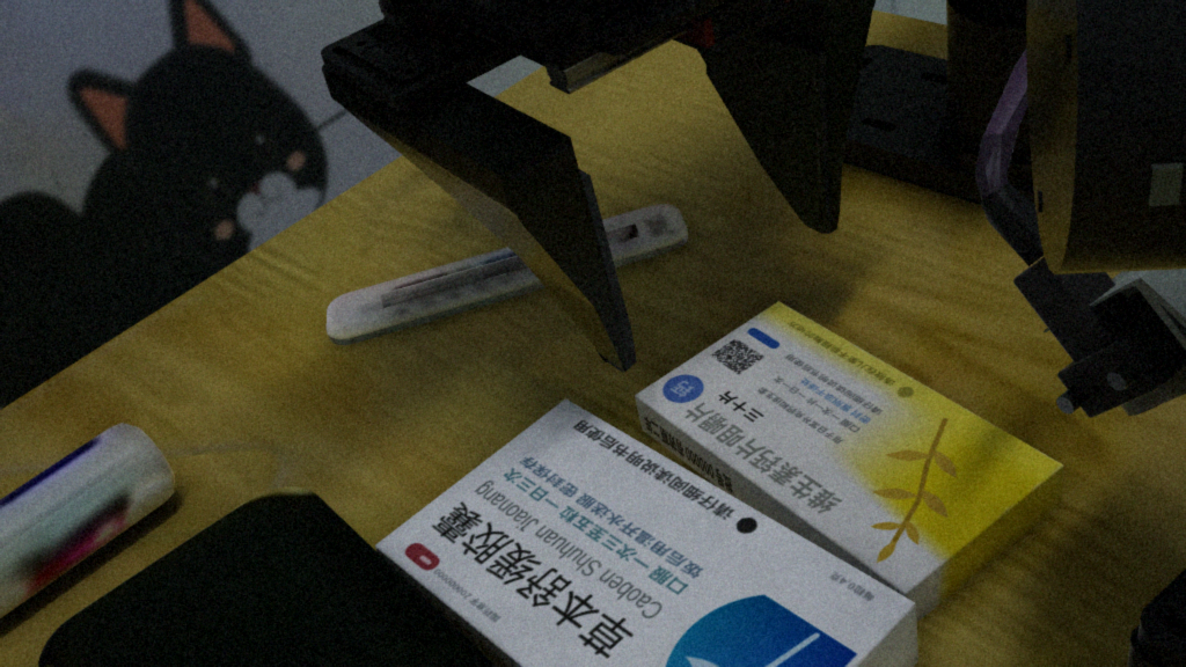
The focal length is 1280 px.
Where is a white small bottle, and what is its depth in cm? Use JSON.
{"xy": [90, 489], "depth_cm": 39.4}
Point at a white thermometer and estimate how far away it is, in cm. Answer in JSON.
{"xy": [461, 293], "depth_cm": 48.0}
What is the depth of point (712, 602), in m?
0.319
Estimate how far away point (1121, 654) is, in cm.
31.3
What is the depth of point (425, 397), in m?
0.440
